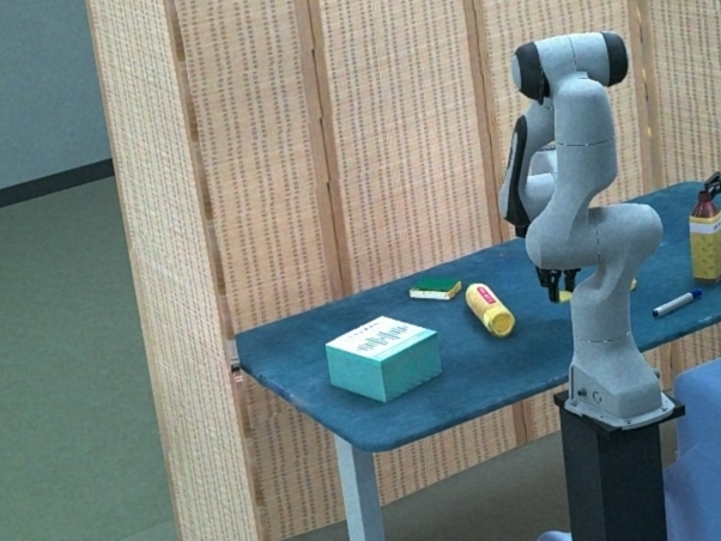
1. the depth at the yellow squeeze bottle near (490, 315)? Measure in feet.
12.2 ft
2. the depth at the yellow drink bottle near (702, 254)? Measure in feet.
12.6 ft
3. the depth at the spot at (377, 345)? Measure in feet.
11.7 ft
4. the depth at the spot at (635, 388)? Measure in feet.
10.7 ft
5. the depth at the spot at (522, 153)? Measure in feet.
11.3 ft
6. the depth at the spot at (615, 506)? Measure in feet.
11.1 ft
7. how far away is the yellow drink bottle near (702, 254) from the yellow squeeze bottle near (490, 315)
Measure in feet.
1.7 ft
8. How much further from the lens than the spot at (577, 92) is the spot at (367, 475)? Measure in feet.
2.0 ft
